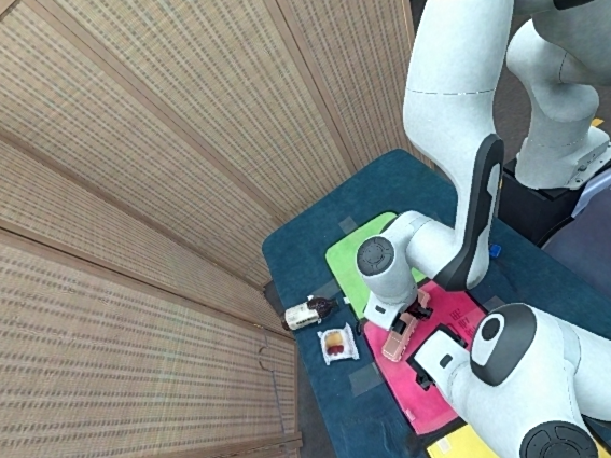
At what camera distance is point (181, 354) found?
92.2cm

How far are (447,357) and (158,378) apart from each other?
0.85m

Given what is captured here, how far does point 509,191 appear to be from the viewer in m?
0.81

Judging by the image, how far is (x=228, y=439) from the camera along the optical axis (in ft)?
3.19

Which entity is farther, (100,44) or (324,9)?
(324,9)

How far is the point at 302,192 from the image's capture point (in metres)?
1.51

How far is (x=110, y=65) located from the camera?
0.91 meters

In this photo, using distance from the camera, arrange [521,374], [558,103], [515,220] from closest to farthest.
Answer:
[521,374] < [558,103] < [515,220]

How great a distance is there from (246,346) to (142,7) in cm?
128.7

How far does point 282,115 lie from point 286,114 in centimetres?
1.5

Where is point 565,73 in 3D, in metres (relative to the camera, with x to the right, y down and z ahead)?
(0.498, -0.295, 0.487)

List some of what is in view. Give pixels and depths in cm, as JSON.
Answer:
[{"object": "white packaged snack", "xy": [339, 346], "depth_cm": 72.4}, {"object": "dark brown bottle", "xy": [292, 317], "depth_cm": 80.6}]

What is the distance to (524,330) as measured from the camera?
287mm

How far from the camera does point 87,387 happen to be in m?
0.67

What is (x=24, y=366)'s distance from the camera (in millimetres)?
592

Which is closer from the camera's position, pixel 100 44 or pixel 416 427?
pixel 416 427

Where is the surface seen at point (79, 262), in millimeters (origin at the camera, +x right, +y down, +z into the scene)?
(-621, 94, 756)

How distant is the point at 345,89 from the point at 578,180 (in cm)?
88.8
